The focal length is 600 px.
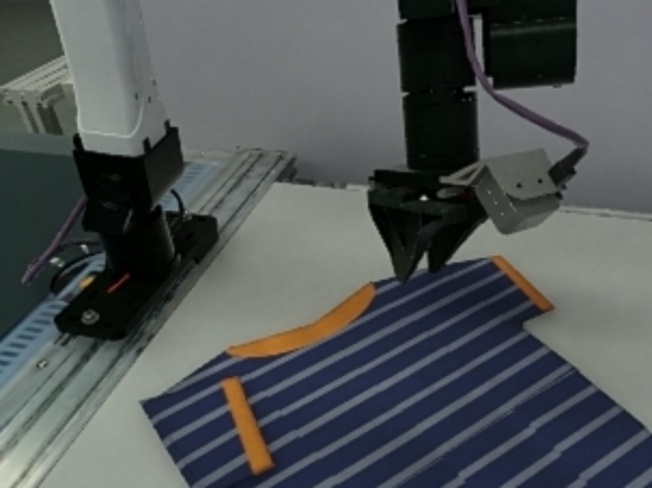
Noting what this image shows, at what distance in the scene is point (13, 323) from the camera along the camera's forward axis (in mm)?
615

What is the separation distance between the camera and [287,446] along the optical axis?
0.457m

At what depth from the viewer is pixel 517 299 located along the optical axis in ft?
1.863

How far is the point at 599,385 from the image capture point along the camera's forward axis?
1.556 feet

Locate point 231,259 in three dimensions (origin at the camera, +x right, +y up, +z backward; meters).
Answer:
(-0.096, -0.020, -0.679)

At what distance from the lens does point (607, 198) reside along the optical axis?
2.486 ft

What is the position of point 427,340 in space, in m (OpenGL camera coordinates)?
(0.097, -0.091, -0.535)

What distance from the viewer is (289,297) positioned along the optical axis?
0.613 meters

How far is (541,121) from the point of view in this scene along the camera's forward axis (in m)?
0.322

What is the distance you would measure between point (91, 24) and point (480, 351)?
403mm

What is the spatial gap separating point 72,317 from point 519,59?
1.464 feet

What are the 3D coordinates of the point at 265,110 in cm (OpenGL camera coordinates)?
(-7.2, 17.9, -85.9)

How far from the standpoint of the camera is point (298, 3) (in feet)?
2.492

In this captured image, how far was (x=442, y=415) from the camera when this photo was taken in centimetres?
46.3
